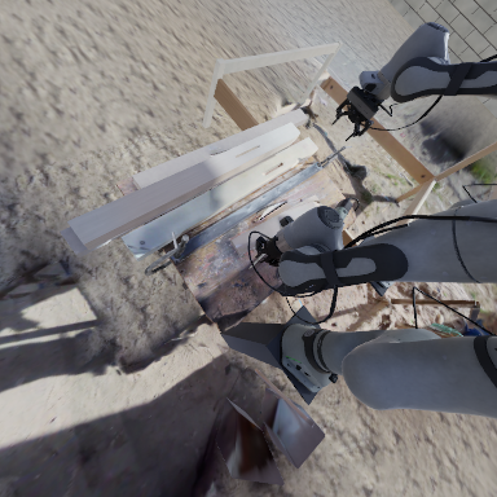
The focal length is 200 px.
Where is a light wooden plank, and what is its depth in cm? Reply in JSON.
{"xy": [189, 184], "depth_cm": 71.3}
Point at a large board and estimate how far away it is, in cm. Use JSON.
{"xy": [185, 212], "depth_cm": 71.4}
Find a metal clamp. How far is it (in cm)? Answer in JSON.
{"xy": [185, 238], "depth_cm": 51.7}
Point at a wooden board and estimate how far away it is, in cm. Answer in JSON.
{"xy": [74, 238], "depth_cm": 59.2}
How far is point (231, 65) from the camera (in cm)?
159.7
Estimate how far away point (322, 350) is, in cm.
55.0
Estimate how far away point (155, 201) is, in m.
0.66
